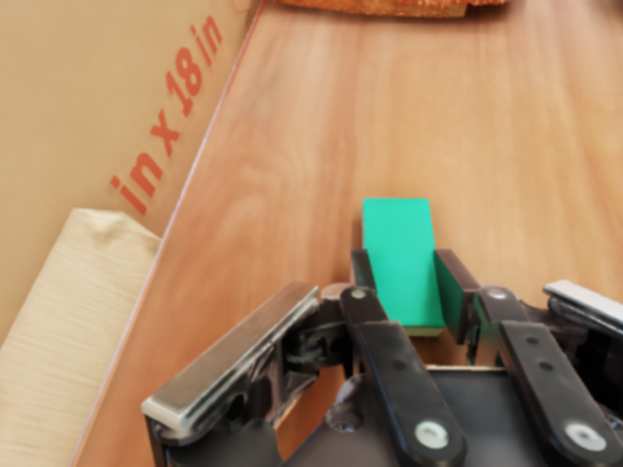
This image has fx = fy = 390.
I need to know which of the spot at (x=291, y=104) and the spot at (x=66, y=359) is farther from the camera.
That's the spot at (x=291, y=104).
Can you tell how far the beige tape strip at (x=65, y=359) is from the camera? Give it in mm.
The beige tape strip at (x=65, y=359) sits about 154 mm away.
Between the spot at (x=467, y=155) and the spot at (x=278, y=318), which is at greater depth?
The spot at (x=467, y=155) is further away.
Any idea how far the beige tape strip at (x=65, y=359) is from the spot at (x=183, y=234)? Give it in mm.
Estimated: 72 mm.
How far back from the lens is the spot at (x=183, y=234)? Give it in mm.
193 mm.
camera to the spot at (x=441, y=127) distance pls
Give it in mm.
220 mm, roughly.
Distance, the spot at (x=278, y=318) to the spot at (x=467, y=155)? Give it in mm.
Close to 153 mm.
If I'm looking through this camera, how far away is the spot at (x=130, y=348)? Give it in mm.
It's 166 mm away.
